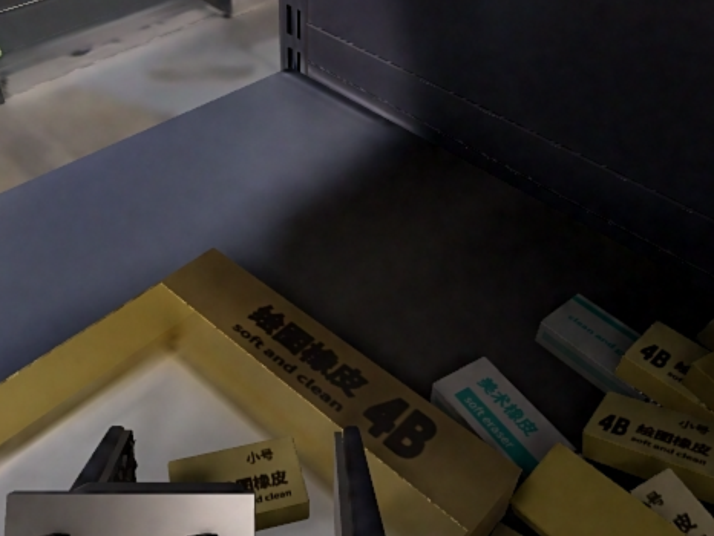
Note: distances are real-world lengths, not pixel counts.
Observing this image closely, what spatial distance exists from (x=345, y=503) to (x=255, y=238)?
15.5cm

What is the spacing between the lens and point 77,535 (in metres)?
0.075

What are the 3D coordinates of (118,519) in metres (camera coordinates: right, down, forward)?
(-0.026, 0.027, 0.076)

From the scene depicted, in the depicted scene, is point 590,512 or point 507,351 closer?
point 590,512

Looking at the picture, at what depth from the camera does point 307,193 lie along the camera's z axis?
0.315m

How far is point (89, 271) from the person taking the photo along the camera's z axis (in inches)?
10.73

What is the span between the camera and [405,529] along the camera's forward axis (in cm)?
20.3

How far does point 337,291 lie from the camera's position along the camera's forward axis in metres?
0.272

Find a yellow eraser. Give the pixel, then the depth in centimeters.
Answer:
[702,446], 20.8 centimeters

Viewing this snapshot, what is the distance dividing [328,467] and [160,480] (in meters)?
0.051

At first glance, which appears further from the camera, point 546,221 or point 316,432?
point 546,221

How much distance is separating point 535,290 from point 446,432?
0.097m

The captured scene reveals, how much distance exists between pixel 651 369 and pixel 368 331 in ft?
0.305

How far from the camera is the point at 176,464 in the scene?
0.201 meters

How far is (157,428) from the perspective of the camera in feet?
0.727

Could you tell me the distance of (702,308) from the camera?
27.5 cm

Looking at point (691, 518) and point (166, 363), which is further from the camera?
point (166, 363)

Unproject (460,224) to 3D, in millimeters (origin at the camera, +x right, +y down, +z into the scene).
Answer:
(44, -19, 304)
